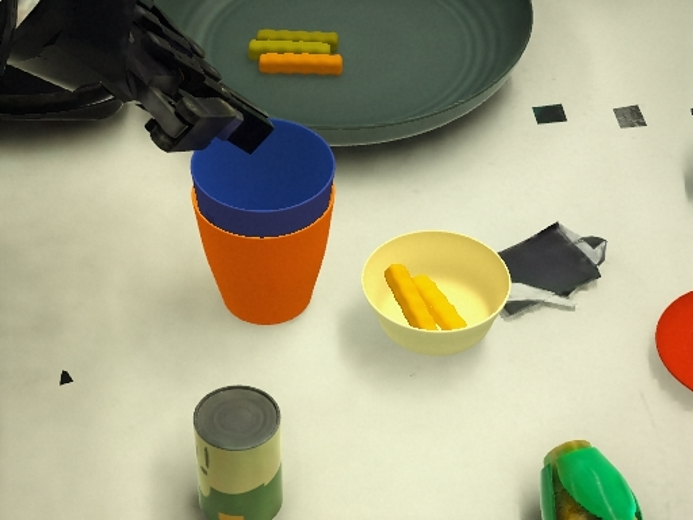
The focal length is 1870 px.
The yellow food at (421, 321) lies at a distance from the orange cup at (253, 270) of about ten centimetres.
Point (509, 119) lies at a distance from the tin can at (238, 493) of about thirty-seven centimetres.
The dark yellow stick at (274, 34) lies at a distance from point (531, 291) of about twenty-eight centimetres.
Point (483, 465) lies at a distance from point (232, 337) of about seventeen centimetres.
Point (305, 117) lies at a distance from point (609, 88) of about twenty centimetres.
